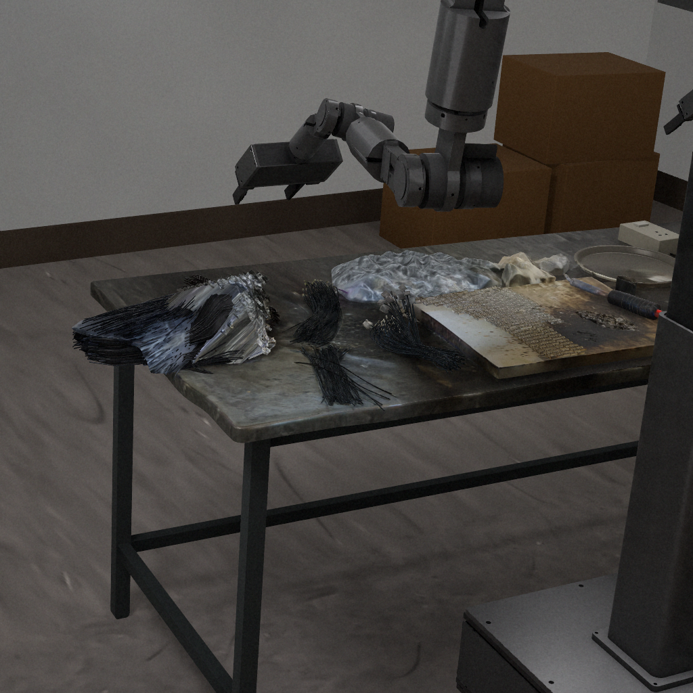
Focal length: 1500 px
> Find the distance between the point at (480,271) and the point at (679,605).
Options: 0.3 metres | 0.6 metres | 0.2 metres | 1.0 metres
1.0 metres
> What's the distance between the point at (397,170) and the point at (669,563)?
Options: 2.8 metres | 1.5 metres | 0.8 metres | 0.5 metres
0.8 metres
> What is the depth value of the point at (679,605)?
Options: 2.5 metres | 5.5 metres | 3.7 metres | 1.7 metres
2.5 metres
